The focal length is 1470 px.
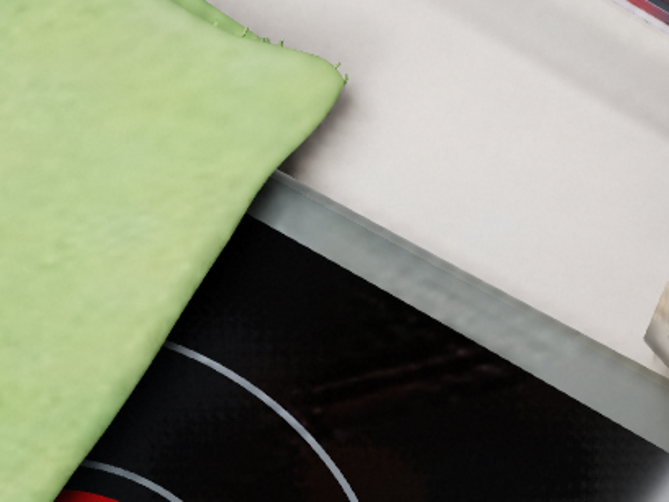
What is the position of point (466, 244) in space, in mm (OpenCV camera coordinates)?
(20, -1, 226)

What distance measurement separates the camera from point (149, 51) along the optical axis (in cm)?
21.1

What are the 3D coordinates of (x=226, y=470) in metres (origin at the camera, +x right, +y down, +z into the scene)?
(-0.017, 0.034, 0.229)

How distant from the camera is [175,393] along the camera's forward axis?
22.7 cm

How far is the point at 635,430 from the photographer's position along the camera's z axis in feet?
0.740

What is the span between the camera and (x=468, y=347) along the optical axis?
0.736 ft

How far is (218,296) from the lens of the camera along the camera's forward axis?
8.84 inches

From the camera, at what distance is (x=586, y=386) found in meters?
0.224

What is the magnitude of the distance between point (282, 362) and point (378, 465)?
0.022m

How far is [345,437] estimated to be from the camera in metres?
0.227

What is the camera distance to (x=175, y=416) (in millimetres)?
228

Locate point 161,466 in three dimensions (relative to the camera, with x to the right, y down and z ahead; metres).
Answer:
(-0.027, 0.034, 0.229)

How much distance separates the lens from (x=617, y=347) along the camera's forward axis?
22.8 centimetres
